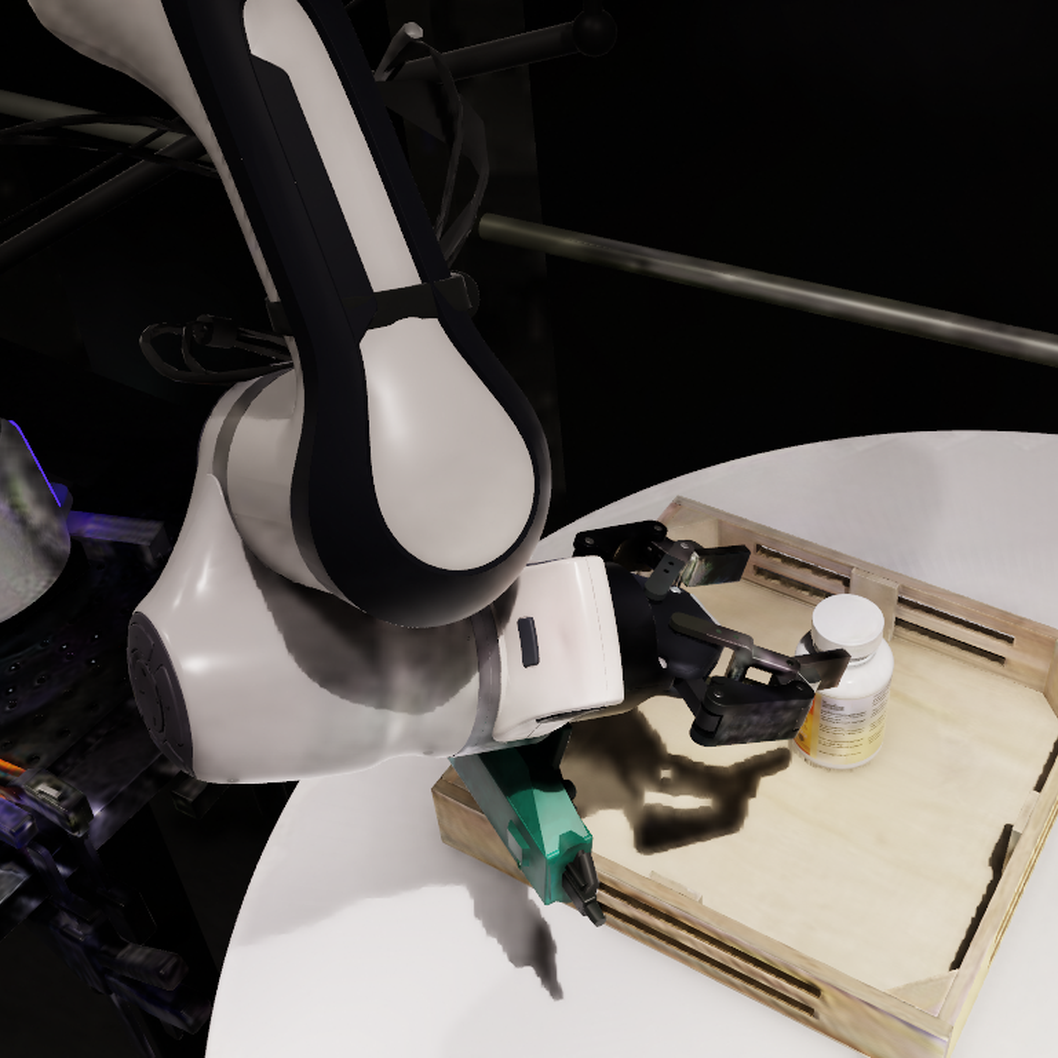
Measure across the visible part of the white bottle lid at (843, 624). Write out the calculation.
Actual span ≈ 3.9 cm
Opposite edges: (812, 618), (882, 632)
Apparent span = √((882 − 812)² + (632 − 618)²) = 71 px
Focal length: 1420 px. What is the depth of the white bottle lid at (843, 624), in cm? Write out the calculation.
Distance = focal length × actual span / apparent span = 1420 × 3.9 / 71 = 78.0 cm
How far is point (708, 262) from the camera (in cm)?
156.4
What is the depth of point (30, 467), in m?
0.976
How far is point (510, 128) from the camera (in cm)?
168.2
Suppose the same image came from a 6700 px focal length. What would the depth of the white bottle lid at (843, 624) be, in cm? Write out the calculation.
Distance = focal length × actual span / apparent span = 6700 × 3.9 / 71 = 368.0 cm
